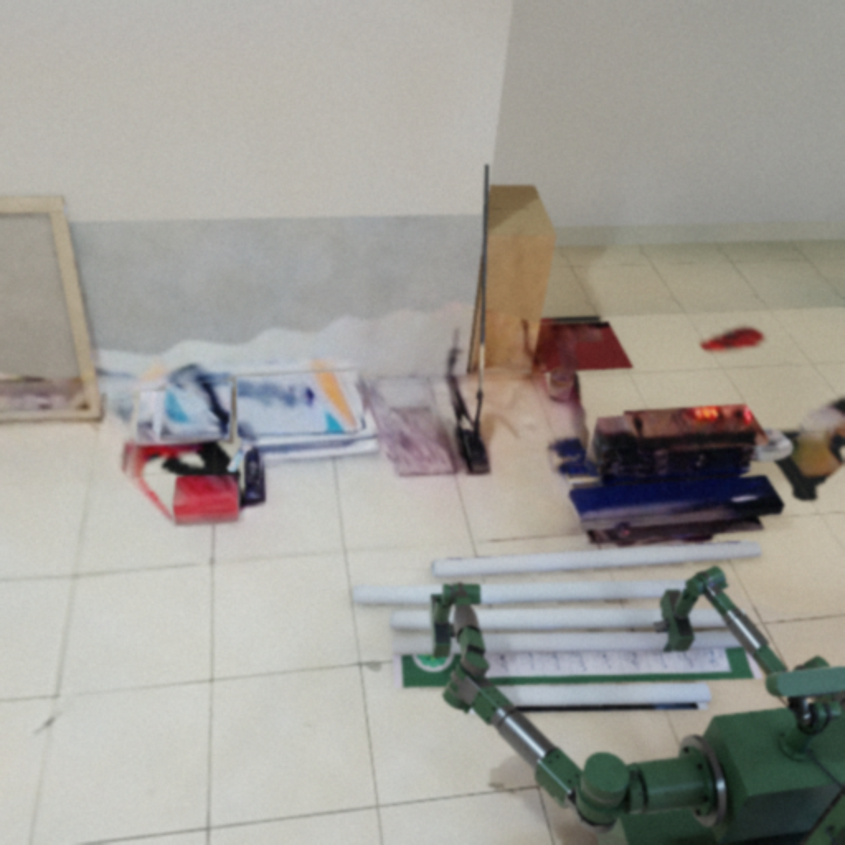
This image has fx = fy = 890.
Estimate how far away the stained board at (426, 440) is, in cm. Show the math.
Actual span ≈ 24.0 cm
Edges: (395, 445), (460, 435)
Span in pixels = √((460 − 395)² + (445 − 435)²) = 66 px
Depth = focal length × actual span / span in pixels = 890 × 24.0 / 66 = 323.6 cm
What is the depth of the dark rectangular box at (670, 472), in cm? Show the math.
Actual span ≈ 63.2 cm
Edges: (568, 481), (752, 465)
Span in pixels = √((752 − 568)² + (481 − 465)²) = 185 px
Depth = focal length × actual span / span in pixels = 890 × 63.2 / 185 = 304.0 cm
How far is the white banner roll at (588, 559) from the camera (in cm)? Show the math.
Actual span ≈ 106.0 cm
Edges: (432, 569), (760, 549)
Span in pixels = √((760 − 432)² + (569 − 549)²) = 329 px
Depth = focal length × actual span / span in pixels = 890 × 106.0 / 329 = 286.7 cm
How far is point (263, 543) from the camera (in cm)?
276.8
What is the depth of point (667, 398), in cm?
345.4
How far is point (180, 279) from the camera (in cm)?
299.9
